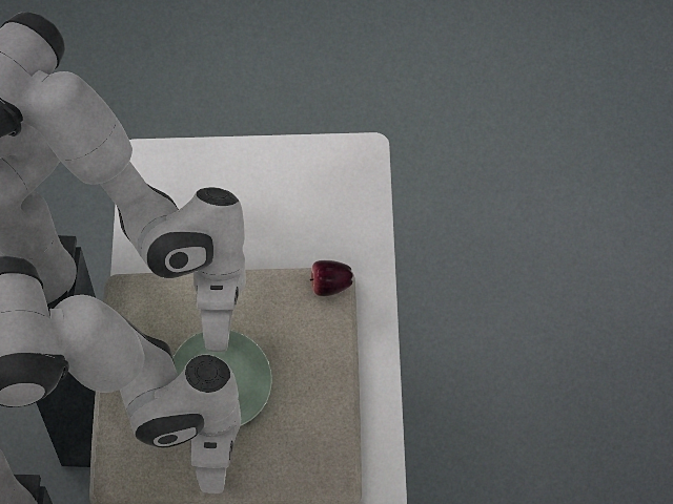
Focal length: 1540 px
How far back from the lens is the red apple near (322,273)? Around 280 cm.
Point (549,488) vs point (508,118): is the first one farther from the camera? No.
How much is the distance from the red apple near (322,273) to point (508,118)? Roughly 137 cm.
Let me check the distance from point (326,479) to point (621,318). 128 cm or so.
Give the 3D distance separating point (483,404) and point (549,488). 25 cm or so.
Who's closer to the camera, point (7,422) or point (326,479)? Point (326,479) is in front.
